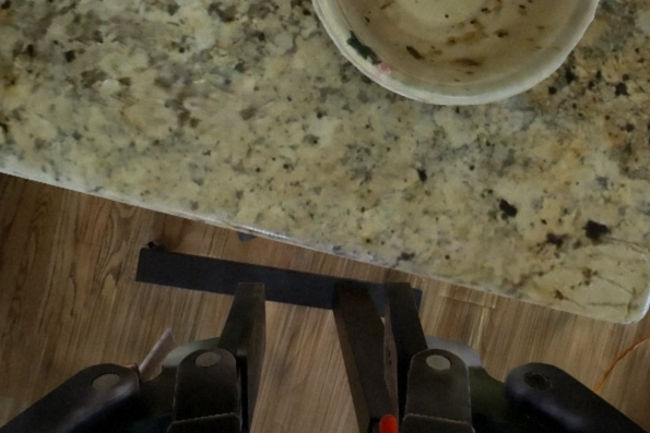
How far do the fingertips need to slide left or right to match up with point (357, 59), in centimeters?
1.9 cm right.

In the gripper's frame, what's the up/down move from the current aim to point (357, 59)?
(A) 6.2 cm down (B) 6.2 cm up
(B) 6.2 cm up

How much distance separates the camera from point (355, 236)?
(A) 14.8 cm (B) 44.2 cm (C) 8.6 cm (D) 25.6 cm
(B) 44.2 cm

what's the forward distance to point (357, 59) from the fingertips along the approach axis
(A) 42.5 cm (B) 11.6 cm (C) 22.2 cm
(C) 22.2 cm

Which way to point (355, 236) from the tool tip, left or right?
(A) left (B) right
(B) right

